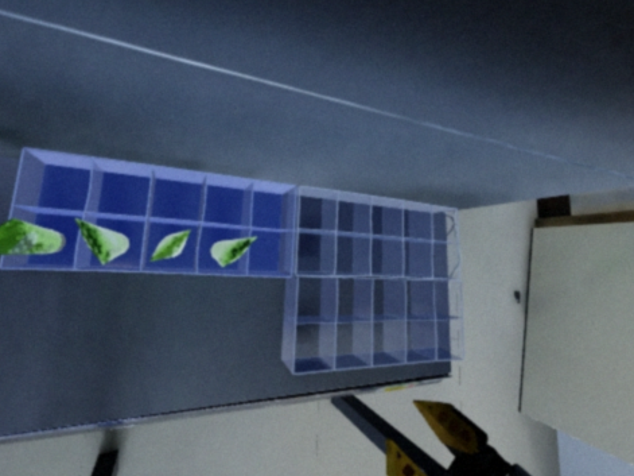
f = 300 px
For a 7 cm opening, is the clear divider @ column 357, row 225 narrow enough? no
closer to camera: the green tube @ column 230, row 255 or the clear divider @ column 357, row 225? the green tube
